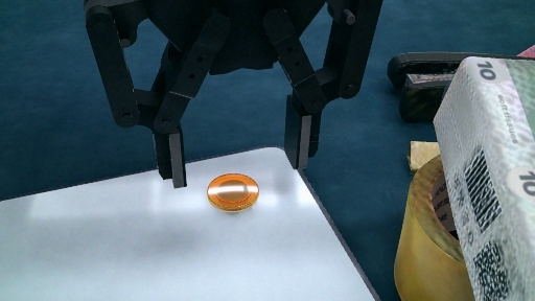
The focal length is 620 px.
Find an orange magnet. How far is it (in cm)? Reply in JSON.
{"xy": [224, 198], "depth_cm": 34.6}
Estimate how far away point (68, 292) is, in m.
0.301
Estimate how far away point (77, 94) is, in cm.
45.1
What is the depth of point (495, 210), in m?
0.227
